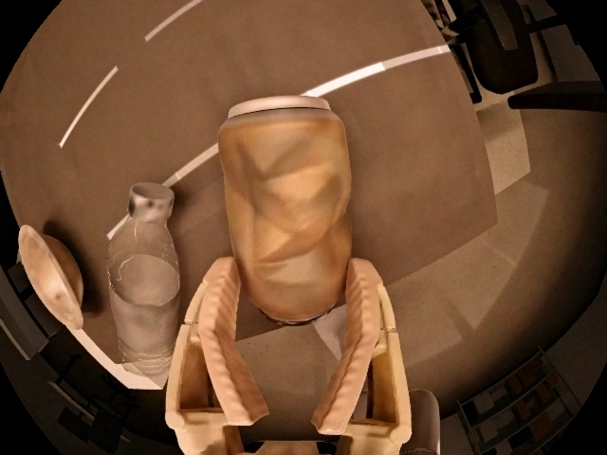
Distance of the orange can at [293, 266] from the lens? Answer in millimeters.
About 108mm.

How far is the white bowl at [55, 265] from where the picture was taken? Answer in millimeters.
About 131mm.

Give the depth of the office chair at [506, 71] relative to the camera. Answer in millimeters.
About 388mm.

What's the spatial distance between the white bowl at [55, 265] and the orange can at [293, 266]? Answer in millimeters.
About 251mm.

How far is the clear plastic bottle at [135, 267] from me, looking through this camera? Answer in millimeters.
About 113mm.

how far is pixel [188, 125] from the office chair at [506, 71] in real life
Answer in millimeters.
About 868mm.

